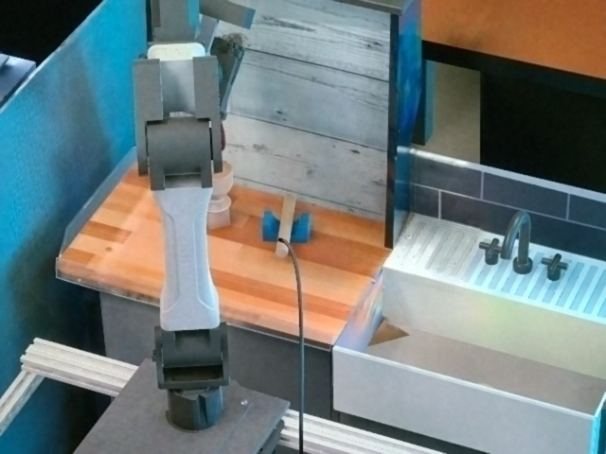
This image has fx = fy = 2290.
The distance between the lens and the wooden cube @ (224, 218) is 3.00 metres.
Between pixel (103, 364) and pixel (112, 15), the one more in the foreground is pixel (103, 364).
In camera coordinates, the pale wooden stick @ (287, 225) has a depth of 2.97 metres.
In camera coordinates, pixel (328, 131) has a depth of 2.96 metres.
The estimated depth of pixel (406, 421) from the camera is 2.85 metres.
Looking through the camera, pixel (122, 93) is about 3.20 metres away.
